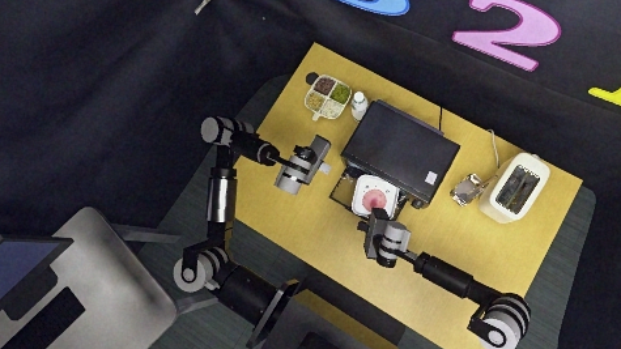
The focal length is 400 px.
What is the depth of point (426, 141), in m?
1.361
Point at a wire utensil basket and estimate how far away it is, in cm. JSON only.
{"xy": [467, 183], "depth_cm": 150.9}
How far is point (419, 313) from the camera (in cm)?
143.6
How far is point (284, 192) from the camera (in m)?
1.566
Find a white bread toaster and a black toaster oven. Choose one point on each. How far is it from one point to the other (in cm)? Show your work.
White bread toaster: at (510, 191), depth ≈ 139.9 cm
Black toaster oven: at (407, 152), depth ≈ 135.9 cm
Gap in the image plane ≈ 39.2 cm
Depth gap = 139.9 - 135.9 = 4.0 cm
Straight-line distance = sqrt(gap in the image plane^2 + depth gap^2) = sqrt(39.2^2 + 4.0^2) = 39.4 cm
